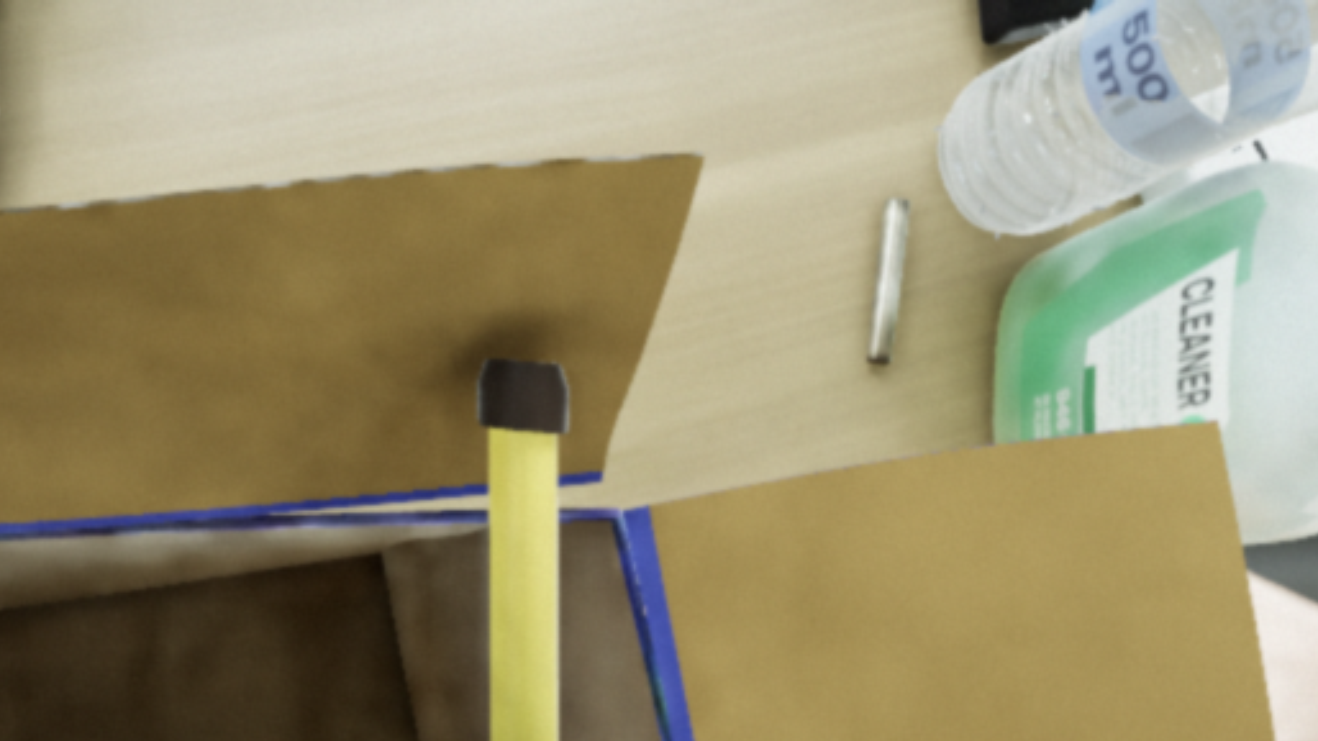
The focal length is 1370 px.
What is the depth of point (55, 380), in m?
0.161
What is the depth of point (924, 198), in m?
0.514
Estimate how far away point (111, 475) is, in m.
0.181
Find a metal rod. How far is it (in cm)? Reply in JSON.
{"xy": [888, 311], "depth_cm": 49.8}
